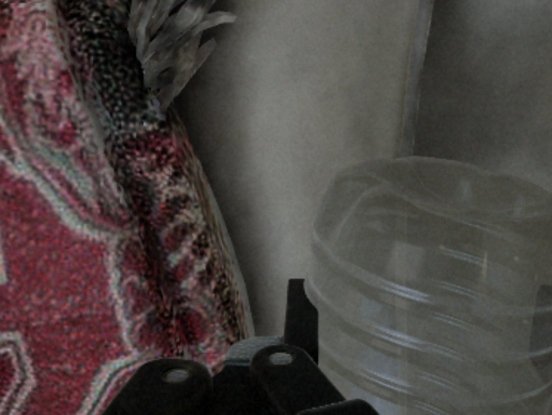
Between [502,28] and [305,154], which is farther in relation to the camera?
[502,28]

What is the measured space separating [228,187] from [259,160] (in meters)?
0.015

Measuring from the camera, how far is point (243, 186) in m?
0.233

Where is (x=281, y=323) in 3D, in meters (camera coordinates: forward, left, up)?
(0.250, -0.002, -0.045)

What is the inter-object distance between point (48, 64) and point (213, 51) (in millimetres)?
57

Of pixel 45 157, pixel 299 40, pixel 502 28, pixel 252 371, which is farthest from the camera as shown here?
pixel 502 28

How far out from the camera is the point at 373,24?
0.768 ft

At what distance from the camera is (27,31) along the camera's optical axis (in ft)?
0.636

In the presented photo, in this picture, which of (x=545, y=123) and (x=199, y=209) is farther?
(x=545, y=123)

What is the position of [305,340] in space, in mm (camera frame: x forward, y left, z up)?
(131, -6, -27)

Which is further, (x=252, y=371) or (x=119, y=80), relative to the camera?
(x=119, y=80)

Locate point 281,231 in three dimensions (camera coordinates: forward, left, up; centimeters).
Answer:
(23.9, -0.2, -0.9)

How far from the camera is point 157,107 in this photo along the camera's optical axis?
0.205 metres

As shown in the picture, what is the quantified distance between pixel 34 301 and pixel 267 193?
0.086 m

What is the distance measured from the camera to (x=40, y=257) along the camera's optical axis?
20.5 centimetres

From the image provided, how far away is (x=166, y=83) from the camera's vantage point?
206mm

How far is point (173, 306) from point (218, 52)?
0.291ft

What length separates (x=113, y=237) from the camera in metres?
0.203

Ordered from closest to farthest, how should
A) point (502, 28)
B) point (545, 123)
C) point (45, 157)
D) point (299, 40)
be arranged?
point (45, 157)
point (299, 40)
point (502, 28)
point (545, 123)

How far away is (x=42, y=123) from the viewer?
0.197 m

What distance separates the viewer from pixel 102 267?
0.205m

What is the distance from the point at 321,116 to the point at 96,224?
0.088m

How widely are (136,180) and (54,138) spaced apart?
0.027 metres
